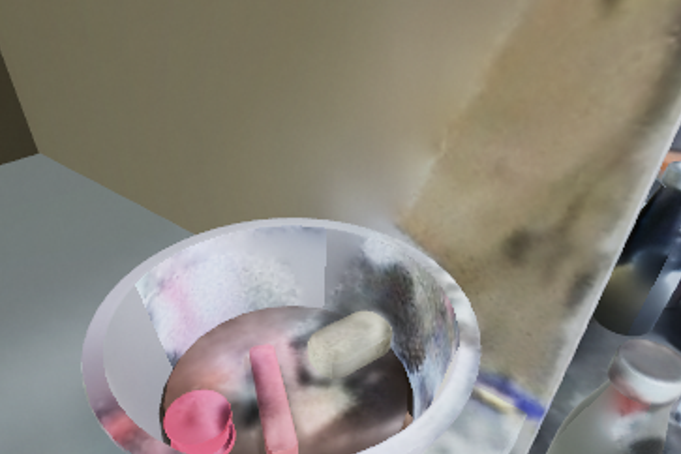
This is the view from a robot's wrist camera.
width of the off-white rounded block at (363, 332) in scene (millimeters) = 16
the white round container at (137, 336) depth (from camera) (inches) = 5.2
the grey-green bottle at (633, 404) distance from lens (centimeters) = 22.8
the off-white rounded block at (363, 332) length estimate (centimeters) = 2.6
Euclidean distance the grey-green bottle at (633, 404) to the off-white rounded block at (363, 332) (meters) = 0.172
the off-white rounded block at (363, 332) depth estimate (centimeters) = 14.0
